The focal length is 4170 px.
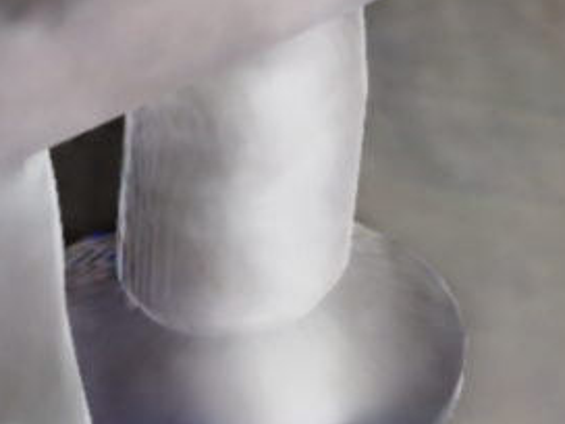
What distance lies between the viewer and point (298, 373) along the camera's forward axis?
0.496 m

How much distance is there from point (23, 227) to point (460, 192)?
0.457 feet

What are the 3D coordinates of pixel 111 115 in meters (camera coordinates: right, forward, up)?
(-0.016, 0.380, 0.009)

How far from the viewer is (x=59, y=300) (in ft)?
1.401

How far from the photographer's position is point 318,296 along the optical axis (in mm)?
495

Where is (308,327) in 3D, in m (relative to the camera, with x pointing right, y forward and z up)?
(0.003, 0.498, -0.014)

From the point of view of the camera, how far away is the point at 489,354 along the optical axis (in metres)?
0.520

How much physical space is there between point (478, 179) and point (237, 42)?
0.538 ft

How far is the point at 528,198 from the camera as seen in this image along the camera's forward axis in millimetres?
543

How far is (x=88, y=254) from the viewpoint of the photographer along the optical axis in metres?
0.516

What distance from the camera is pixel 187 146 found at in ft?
1.559

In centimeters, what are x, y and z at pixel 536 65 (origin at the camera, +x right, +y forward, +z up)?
(3.4, 56.3, 2.0)

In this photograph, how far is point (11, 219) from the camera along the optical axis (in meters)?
0.411

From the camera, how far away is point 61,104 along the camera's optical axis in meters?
0.375

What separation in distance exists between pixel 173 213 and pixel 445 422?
5.1 cm
